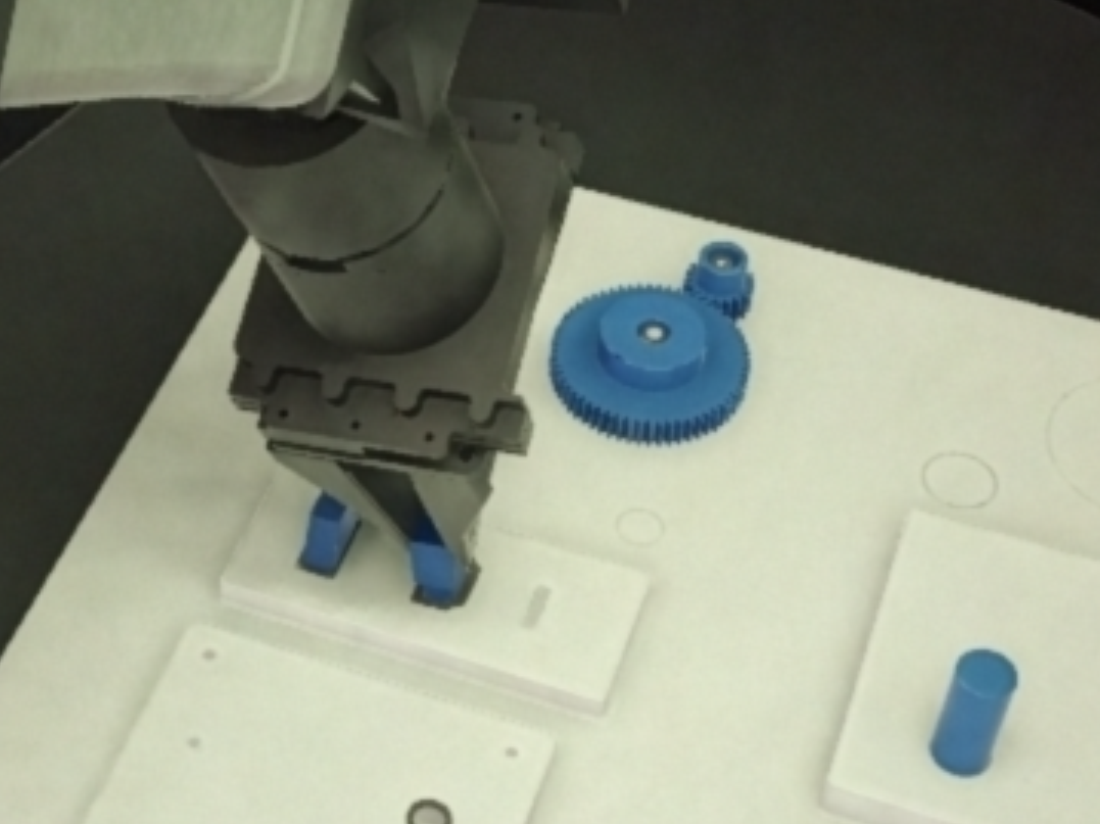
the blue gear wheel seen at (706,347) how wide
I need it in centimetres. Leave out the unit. 6.2
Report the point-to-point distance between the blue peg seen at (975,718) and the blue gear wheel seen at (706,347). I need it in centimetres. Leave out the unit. 17.3
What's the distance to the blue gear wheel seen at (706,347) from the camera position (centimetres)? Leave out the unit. 78.2
